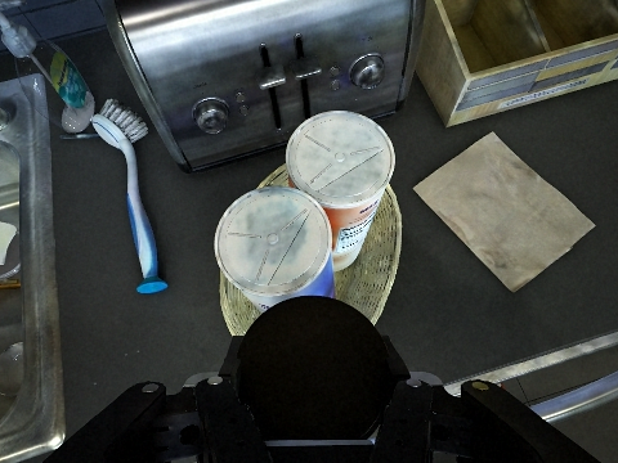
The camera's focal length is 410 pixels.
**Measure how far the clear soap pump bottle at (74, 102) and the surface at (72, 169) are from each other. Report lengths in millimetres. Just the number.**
83

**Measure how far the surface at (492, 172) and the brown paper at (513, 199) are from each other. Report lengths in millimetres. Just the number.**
39

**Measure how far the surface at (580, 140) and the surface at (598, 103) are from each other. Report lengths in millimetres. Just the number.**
66

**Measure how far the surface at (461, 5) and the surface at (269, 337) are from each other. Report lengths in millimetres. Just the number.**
560

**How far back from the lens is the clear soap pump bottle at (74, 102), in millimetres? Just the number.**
504

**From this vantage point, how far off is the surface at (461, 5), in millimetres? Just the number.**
550

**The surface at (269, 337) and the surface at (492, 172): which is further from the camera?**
surface at (492, 172)

